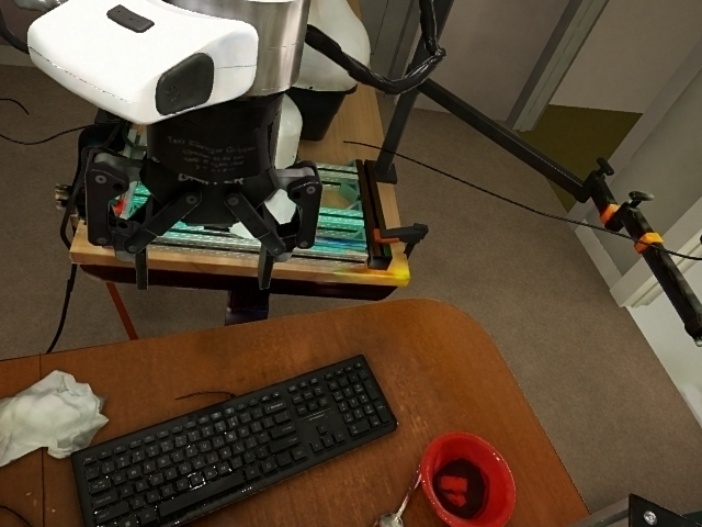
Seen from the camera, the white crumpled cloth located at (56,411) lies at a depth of 29.2in.
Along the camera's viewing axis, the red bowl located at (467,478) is 32.3in out.
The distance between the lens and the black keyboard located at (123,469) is 27.6in.
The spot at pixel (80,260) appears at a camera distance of 35.0in.
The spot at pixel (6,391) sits 29.6in from the camera.
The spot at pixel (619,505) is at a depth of 23.0in.
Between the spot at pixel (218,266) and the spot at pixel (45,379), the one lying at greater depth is the spot at pixel (218,266).
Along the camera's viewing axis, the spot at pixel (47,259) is 70.9in out.
